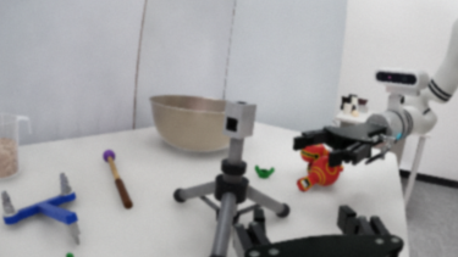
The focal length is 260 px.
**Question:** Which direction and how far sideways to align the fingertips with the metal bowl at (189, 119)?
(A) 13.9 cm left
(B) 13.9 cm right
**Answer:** (A)

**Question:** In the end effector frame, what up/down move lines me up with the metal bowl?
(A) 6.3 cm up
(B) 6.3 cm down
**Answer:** (A)

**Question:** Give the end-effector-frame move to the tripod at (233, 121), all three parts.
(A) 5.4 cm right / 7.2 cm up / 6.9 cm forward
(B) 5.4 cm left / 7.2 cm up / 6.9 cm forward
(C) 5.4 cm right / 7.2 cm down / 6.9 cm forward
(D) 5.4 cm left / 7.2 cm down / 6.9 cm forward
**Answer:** (B)

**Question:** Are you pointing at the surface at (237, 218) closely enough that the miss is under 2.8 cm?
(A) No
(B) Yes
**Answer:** (A)

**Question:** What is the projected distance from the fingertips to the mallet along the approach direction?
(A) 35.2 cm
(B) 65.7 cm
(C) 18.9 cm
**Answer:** (C)

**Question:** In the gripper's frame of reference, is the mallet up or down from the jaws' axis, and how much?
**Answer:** 0.7 cm up

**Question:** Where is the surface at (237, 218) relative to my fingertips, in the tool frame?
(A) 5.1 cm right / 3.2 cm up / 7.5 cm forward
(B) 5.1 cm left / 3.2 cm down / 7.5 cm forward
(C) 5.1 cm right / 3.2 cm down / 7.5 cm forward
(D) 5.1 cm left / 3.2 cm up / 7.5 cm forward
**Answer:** (B)

